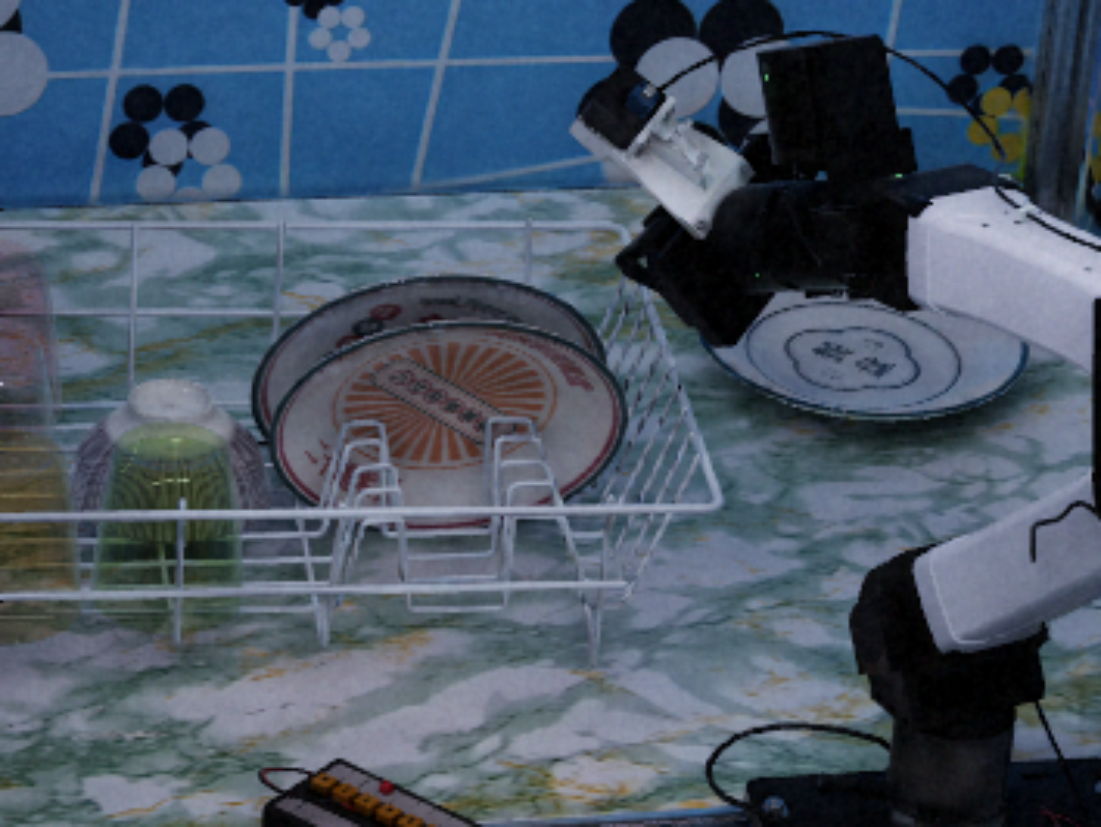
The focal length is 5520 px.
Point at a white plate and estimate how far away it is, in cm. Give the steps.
Location: (384, 371)
Edge pixels: (274, 413), (628, 413)
Size in the image = 628 - 274 = 354 px
Physical size ≈ 19.4 cm
Depth = focal length * physical size / size in the image = 5520 * 19.4 / 354 = 302.5 cm
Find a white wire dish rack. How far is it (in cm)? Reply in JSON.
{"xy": [611, 511], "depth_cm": 289.9}
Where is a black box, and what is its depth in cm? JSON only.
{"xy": [325, 803], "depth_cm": 279.4}
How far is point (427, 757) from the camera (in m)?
2.892
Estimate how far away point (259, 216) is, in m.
3.405
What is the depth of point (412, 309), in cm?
302.1
